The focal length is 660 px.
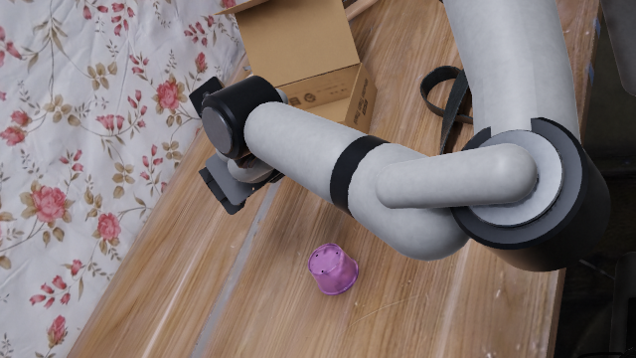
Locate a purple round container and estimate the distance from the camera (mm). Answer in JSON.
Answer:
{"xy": [327, 269], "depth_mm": 835}

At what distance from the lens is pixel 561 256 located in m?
0.408

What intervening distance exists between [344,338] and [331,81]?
478 millimetres

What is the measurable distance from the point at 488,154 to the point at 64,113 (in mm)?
862

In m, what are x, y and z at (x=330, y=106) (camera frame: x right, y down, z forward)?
(0.022, -0.125, 1.142)

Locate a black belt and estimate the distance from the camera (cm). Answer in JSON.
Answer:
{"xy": [424, 89], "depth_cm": 102.9}

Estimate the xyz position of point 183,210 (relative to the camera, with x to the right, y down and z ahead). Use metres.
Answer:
(-0.236, 0.055, 1.155)

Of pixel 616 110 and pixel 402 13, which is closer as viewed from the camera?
pixel 402 13

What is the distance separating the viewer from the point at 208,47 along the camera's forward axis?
138.5 cm

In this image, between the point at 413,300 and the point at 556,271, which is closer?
the point at 556,271

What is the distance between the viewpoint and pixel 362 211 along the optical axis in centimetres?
46.8

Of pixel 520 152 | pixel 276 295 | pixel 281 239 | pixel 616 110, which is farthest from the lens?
pixel 616 110

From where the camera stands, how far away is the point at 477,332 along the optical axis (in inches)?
28.27

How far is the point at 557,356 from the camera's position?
5.157 feet

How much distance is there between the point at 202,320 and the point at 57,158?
364 millimetres

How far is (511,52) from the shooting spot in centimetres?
43.3

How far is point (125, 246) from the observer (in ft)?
3.794

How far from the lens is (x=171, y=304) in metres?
1.000

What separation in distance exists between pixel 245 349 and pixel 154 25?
2.257 feet
